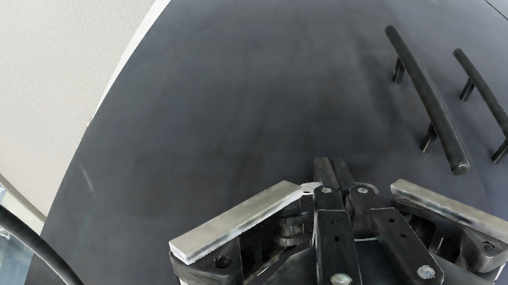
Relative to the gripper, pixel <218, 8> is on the left.
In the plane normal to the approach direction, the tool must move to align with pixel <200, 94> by 9.3 centimetres to the left and 3.0 centimetres up.
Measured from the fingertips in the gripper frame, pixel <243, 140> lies 5.3 centimetres to the left, 0.6 centimetres up and 3.6 centimetres forward.
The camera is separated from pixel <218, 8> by 35.7 centimetres.
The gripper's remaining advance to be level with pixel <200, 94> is 8.2 centimetres.
